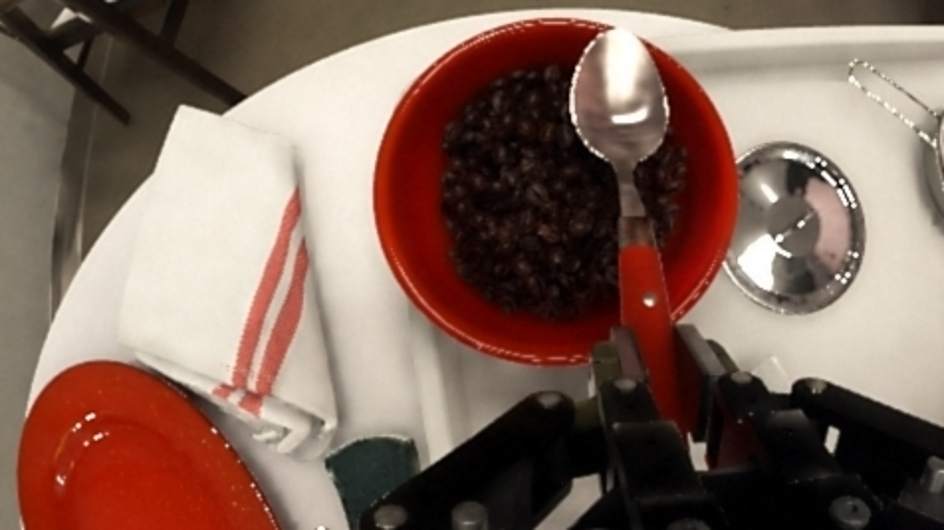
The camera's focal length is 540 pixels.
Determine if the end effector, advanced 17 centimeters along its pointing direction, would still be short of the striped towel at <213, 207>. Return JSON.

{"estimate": false}

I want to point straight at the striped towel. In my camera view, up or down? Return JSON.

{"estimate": "up"}

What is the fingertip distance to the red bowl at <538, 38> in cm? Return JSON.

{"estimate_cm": 16.1}

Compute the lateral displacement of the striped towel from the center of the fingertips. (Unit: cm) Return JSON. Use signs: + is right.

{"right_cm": -21.4}

